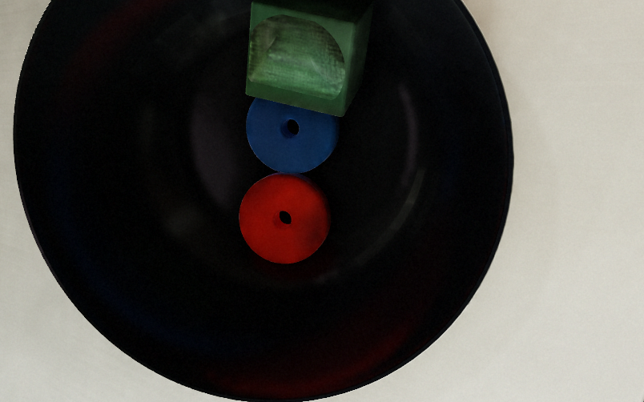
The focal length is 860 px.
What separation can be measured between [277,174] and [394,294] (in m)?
0.066

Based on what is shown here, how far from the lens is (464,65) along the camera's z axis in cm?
29.9

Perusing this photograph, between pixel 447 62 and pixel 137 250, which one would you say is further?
pixel 137 250

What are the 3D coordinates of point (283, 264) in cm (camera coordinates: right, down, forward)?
(-1.6, 2.6, 35.5)

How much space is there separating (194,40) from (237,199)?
0.067 meters

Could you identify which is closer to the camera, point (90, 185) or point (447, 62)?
point (447, 62)

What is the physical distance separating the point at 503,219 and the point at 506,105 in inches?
1.43

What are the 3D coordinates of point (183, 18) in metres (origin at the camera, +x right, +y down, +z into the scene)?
(-0.054, -0.071, 0.335)

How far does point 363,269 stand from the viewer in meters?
0.343

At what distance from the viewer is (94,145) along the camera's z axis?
336 mm

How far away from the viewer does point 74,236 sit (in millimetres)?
324

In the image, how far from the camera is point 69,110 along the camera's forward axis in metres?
0.323

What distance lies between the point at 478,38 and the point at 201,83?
13.2 centimetres

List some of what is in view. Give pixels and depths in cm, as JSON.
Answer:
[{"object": "red round toy block", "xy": [306, 242], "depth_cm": 34.2}, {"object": "green toy block", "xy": [292, 30], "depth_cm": 29.9}]

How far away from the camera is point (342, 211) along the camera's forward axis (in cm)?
34.9

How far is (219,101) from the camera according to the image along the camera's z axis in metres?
0.350

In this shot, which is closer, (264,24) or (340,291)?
(264,24)

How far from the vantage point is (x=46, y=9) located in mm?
289
